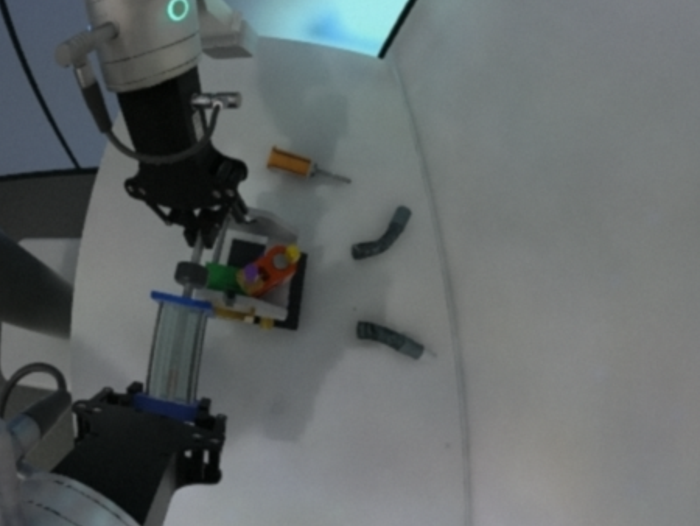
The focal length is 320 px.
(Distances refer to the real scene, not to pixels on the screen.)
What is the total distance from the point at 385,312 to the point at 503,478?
1.099ft

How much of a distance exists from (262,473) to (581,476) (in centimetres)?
41.3

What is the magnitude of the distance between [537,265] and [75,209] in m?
1.542

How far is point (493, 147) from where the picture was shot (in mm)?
438

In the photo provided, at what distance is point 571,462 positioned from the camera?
0.273 metres

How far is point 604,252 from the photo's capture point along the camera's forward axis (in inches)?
10.77

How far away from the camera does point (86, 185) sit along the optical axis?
3.341ft

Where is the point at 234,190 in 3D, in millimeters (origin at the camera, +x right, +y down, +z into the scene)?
(-72, -45, 186)

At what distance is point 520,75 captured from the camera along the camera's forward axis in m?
0.367

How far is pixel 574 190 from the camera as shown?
0.309 m

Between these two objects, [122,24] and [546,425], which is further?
[546,425]

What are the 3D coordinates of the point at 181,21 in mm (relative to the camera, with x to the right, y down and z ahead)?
(-78, -113, 103)

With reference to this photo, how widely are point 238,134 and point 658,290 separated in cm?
62.8

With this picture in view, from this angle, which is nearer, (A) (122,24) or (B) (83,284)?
(A) (122,24)

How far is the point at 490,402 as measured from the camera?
0.430 meters

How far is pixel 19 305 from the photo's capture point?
37.8 cm

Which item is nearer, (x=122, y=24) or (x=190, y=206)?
(x=122, y=24)
